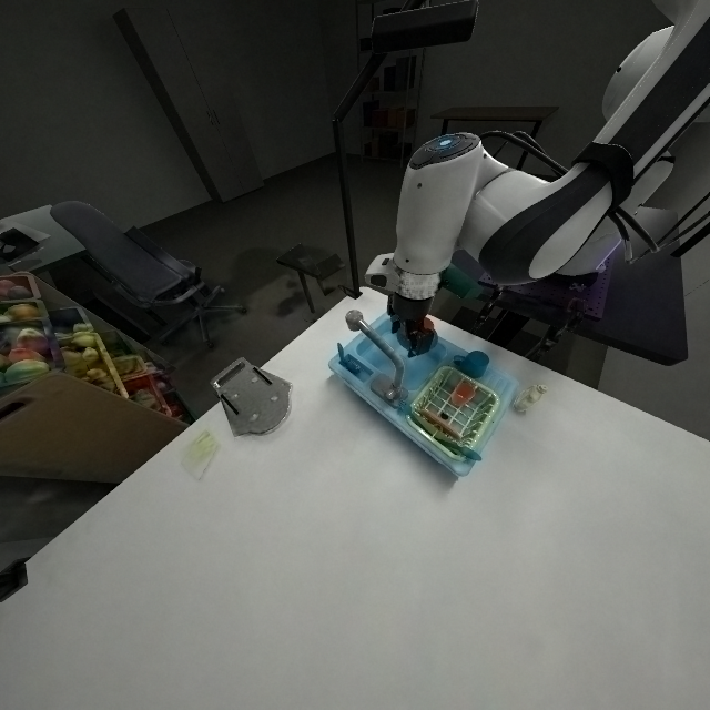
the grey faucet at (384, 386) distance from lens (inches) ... 18.7
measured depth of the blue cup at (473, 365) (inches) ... 18.0
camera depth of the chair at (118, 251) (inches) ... 44.6
